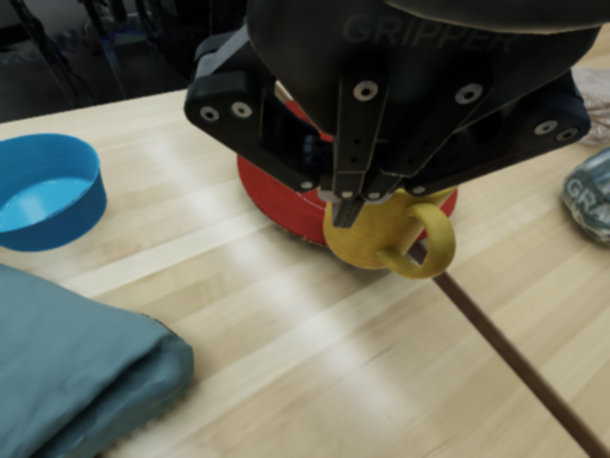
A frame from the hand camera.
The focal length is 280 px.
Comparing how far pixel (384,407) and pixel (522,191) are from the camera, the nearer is pixel (384,407).
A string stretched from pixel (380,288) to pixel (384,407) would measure 0.10 m.
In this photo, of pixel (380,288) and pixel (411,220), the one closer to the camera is pixel (411,220).
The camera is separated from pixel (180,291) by 0.25 m.
